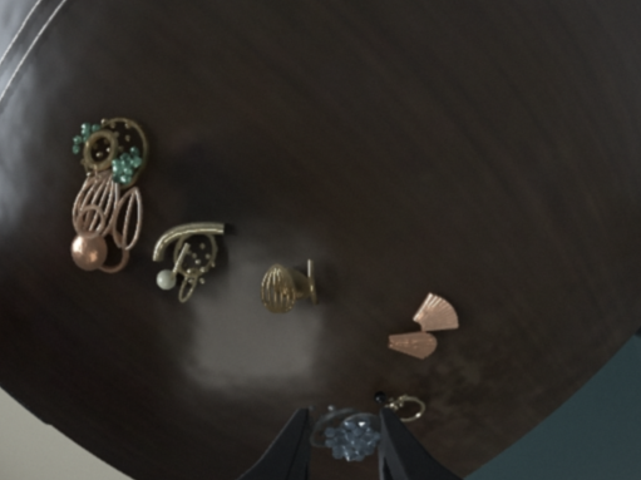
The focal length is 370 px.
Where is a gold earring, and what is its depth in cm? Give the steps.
Position in the image: (286, 282)
Endpoints: (261, 290), (314, 283)
Size in pixels = sqrt((314 - 261)**2 + (290 - 283)**2) = 53 px
True size ~ 2.0 cm
Distance = focal length * true size / size in pixels = 370 * 2.0 / 53 = 14.0 cm
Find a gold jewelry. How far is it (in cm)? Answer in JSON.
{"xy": [164, 281], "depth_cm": 12.7}
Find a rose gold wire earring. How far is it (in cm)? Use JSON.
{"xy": [105, 178], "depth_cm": 11.4}
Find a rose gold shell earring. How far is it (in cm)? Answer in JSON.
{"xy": [425, 346], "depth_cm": 15.5}
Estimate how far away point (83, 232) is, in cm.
11.5
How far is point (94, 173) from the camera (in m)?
0.114
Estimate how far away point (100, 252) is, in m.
0.118
